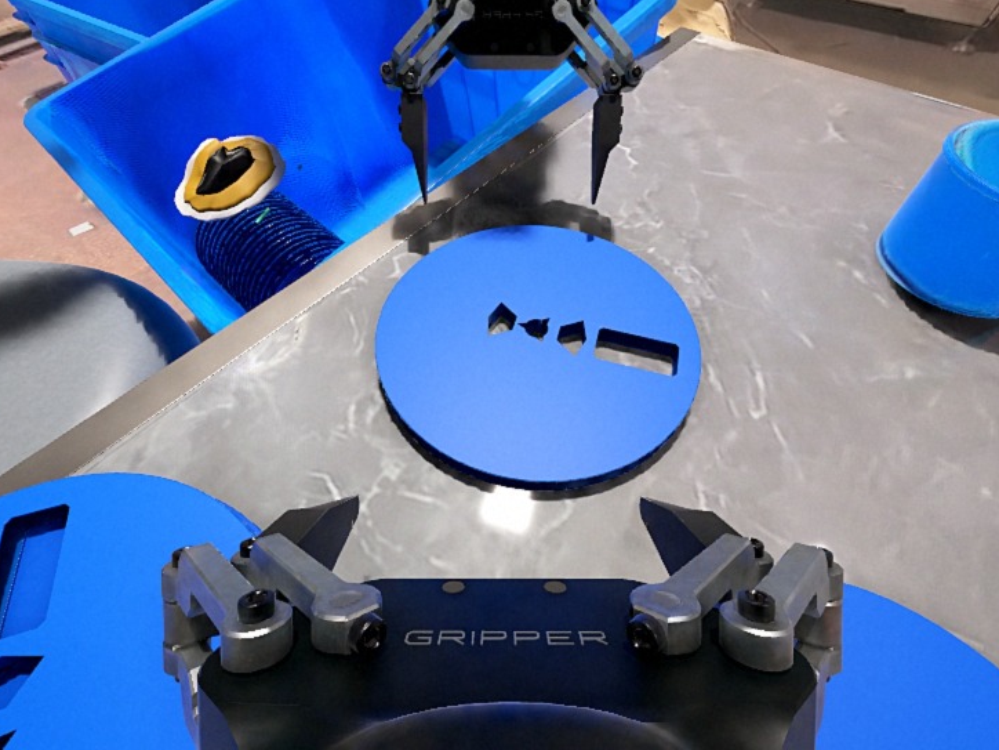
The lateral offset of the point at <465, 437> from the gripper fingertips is 0.015m to the left.
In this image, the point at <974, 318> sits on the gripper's right.
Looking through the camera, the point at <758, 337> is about 0.281m away.
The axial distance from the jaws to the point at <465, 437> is 0.038m.
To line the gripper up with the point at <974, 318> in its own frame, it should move 0.287m to the right and 0.072m up.
